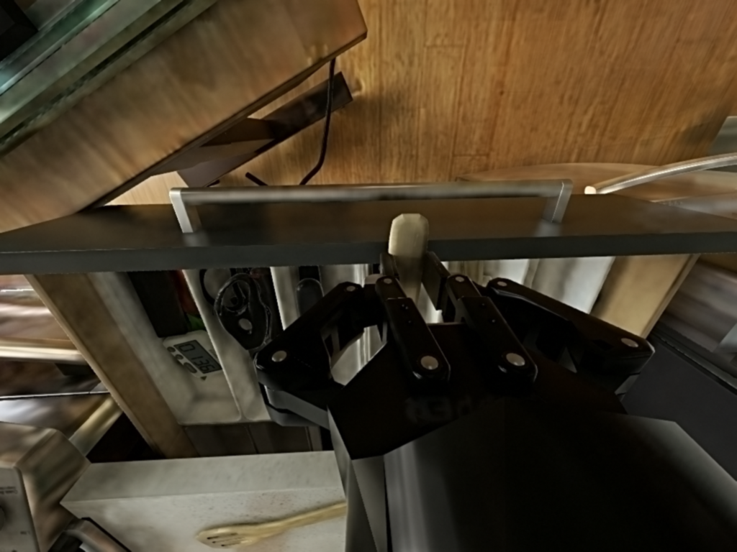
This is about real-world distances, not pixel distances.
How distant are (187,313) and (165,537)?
275 mm

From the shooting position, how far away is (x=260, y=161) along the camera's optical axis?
3.061 ft

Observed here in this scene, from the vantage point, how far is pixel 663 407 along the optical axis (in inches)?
11.81

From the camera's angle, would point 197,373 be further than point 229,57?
Yes

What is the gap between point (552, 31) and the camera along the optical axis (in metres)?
0.796

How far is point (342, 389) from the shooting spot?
76mm

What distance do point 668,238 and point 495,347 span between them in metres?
0.241

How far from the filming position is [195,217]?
22.2 cm

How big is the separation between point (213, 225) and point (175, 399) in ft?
1.000

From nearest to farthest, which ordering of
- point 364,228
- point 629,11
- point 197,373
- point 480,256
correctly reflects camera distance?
point 480,256, point 364,228, point 197,373, point 629,11

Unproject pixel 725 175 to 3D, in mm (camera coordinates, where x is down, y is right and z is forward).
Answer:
(-234, 832, 595)

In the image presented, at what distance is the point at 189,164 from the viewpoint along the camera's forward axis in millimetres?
462

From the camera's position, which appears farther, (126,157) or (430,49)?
(430,49)

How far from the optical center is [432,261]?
0.152 metres

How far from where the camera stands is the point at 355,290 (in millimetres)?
119

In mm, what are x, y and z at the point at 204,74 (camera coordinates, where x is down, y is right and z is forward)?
(-186, -151, 235)

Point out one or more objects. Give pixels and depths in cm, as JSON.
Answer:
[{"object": "wooden utensil", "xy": [214, 540], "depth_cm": 31.5}, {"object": "utensil drawer", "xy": [323, 236], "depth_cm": 20.6}]

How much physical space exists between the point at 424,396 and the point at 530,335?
0.231 ft
